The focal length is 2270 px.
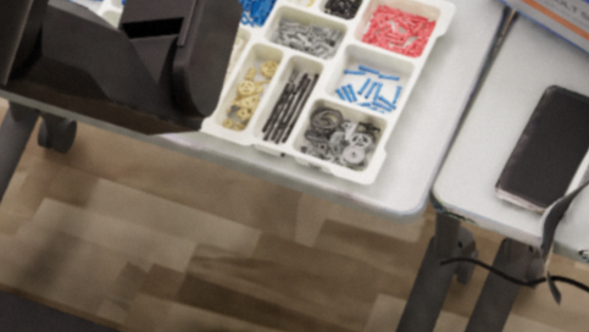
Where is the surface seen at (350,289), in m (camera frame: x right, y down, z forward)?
(0.078, 0.172, 3.154)

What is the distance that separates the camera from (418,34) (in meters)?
2.606

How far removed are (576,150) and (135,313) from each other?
858 mm

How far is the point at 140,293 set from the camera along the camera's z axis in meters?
3.158

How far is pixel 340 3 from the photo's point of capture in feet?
8.662

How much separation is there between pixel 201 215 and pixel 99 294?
0.623 ft

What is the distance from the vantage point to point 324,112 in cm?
253.1

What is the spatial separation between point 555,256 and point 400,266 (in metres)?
0.218

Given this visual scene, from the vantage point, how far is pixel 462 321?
312.1 centimetres

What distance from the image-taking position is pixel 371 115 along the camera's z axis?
251.7 centimetres

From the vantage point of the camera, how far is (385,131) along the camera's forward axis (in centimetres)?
250.4

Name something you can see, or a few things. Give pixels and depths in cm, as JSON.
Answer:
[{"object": "smartphone", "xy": [531, 186], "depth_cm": 247.7}]

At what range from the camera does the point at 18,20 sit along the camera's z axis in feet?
6.593

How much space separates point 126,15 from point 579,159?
0.529 meters

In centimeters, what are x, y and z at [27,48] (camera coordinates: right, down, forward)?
(-24.3, -10.7, 207.0)
